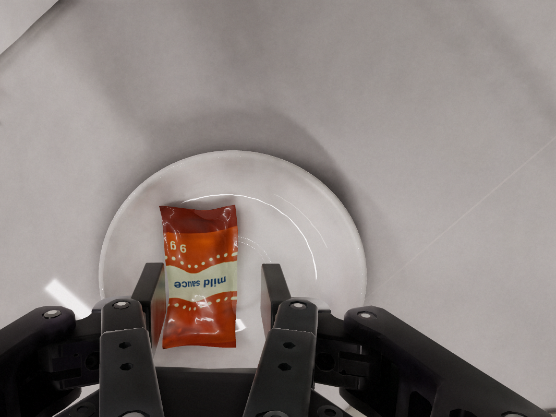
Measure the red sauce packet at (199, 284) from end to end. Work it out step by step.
Real size ≈ 6.7 cm
Opposite edges: (198, 209), (201, 345)
Size in the image = √((201 - 198)² + (345 - 209)²) = 136 px
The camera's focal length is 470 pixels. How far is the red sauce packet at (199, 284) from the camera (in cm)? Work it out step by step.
Distance = focal length × real size / size in the image = 470 × 6.7 / 136 = 23.2 cm
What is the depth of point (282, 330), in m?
0.117
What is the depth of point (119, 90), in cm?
21.1
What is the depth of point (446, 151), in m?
0.218
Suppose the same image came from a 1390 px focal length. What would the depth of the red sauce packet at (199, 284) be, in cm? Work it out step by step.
Distance = focal length × real size / size in the image = 1390 × 6.7 / 136 = 68.5 cm
